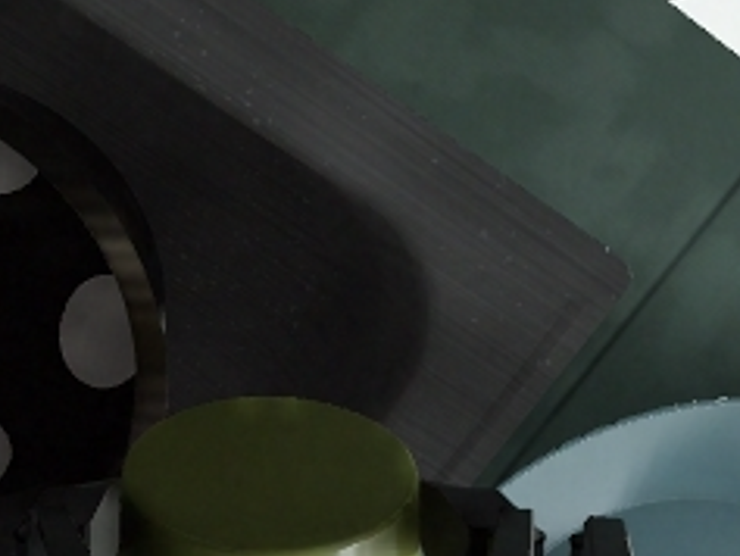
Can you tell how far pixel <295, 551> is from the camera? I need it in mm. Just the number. 177
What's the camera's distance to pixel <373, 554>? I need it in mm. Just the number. 185
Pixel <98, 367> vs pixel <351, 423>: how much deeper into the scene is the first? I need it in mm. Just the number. 184
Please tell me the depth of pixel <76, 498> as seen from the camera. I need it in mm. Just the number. 173
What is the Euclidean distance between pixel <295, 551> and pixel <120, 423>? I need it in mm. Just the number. 289
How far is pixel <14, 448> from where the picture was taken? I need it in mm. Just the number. 454
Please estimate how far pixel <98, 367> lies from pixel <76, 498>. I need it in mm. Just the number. 244
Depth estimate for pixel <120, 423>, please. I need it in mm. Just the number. 444
